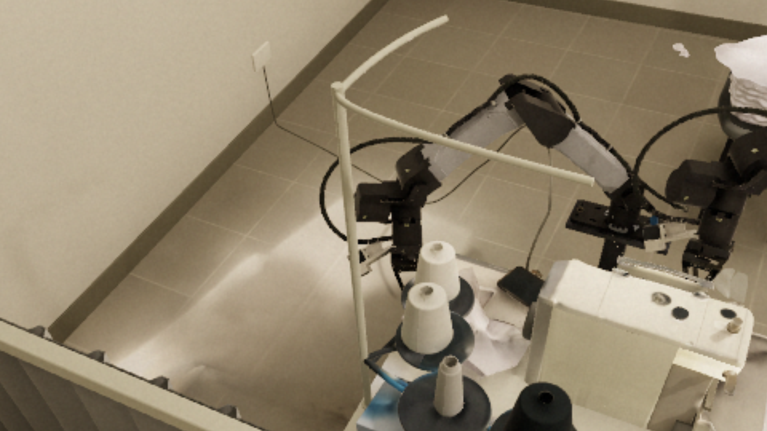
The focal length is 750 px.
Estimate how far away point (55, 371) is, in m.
1.013
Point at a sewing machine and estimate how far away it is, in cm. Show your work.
Location: (657, 383)
Edges: (535, 312), (736, 376)
Span in pixels = sqrt((736 - 535)^2 + (376 - 312)^2) = 211 px
Real span: about 29.9 cm
Distance = focal length * real span / span in pixels = 750 * 29.9 / 211 = 106.3 cm
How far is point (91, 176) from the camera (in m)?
2.377
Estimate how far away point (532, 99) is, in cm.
126.4
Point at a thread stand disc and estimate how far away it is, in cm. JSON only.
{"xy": [422, 422], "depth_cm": 111.6}
